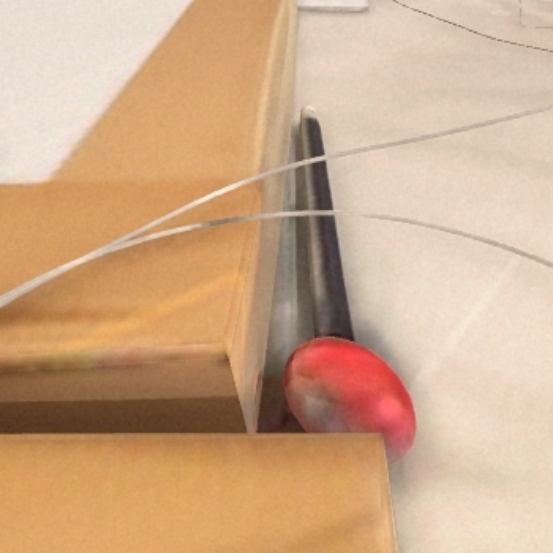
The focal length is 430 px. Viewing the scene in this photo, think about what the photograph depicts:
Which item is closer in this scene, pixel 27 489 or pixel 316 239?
pixel 27 489

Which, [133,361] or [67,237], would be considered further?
[67,237]

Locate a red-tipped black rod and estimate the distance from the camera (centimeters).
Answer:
(349, 376), 8.9 centimeters

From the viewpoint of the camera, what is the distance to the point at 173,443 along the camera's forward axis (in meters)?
0.064

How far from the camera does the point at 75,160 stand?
11.8 centimetres

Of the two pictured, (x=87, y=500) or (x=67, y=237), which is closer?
(x=87, y=500)

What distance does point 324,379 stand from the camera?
8.8cm

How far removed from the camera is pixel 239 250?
0.087 m

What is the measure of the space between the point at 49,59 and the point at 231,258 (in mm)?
149

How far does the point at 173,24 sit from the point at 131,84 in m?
0.073

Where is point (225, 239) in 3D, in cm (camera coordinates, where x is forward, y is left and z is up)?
(8.9, 1.0, 0.8)

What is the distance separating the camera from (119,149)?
0.398ft

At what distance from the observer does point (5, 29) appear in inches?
8.12

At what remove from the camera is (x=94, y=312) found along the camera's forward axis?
0.078m

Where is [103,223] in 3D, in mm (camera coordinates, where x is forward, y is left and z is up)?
(97, 36, 12)

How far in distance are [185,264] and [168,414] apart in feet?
0.089

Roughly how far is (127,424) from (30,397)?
17 mm

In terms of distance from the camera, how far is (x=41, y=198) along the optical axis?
0.106 metres
